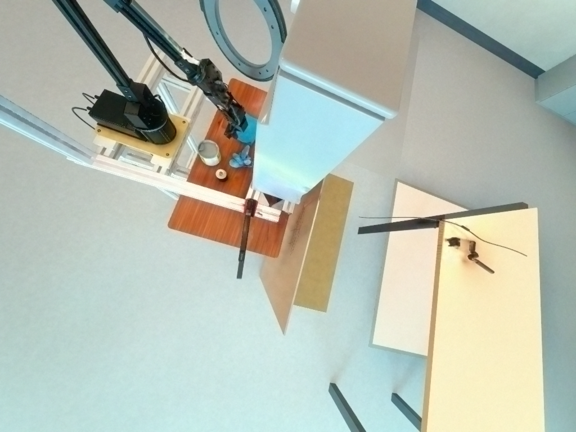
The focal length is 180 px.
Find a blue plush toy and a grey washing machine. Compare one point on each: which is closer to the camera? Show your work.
Blue plush toy: at (243, 156), depth ≈ 61.4 cm
Grey washing machine: at (312, 78), depth ≈ 18.6 cm
Comparison: 18.6 < 61.4
Closer: grey washing machine
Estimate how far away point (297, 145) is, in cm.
29.7
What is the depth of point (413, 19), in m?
0.232
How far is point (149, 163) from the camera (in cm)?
60.2
